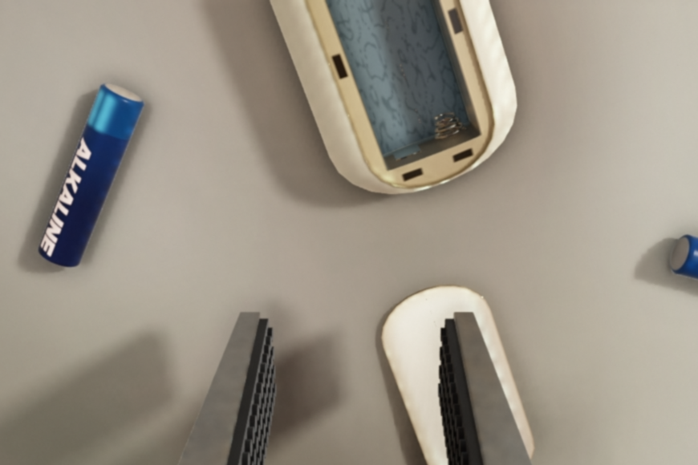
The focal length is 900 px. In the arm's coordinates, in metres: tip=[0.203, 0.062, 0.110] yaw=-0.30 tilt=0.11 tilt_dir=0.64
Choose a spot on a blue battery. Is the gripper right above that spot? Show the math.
Blue battery: pixel (82, 188)
Spot straight below the gripper: (350, 309)
Gap right in the picture ~ -0.061 m
Gap up in the picture ~ 0.035 m
Picture right, in the arm's axes = (cos(yaw), sin(yaw)) = (cos(-0.30), sin(-0.30)) = (0.955, -0.296)
Picture up, in the arm's axes = (-sin(yaw), cos(yaw)) = (0.296, 0.955)
Move = gap right * picture right + gap up * picture up = -0.061 * (0.955, -0.296) + 0.035 * (0.296, 0.955) = (-0.048, 0.051) m
New position = tip + move = (0.203, 0.062) + (-0.048, 0.051) = (0.155, 0.113) m
Distance to move = sqrt((-0.048)**2 + 0.051**2) = 0.070 m
Lined up (within 0.02 m)? 0.070 >= 0.02, so no
